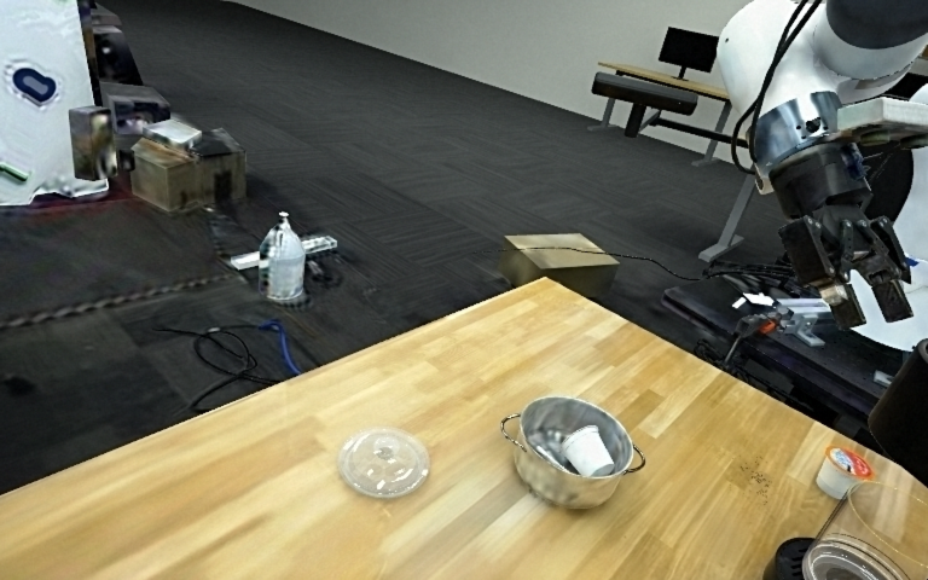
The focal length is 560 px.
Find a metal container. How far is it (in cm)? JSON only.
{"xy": [554, 413], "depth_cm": 64.6}
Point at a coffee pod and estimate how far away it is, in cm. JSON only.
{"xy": [834, 480], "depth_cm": 64.5}
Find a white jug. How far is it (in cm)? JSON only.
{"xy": [286, 274], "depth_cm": 211.8}
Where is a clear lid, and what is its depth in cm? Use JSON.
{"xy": [394, 459], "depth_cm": 56.1}
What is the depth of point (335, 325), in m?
2.086
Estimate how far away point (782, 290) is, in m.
1.168
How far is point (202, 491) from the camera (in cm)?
50.9
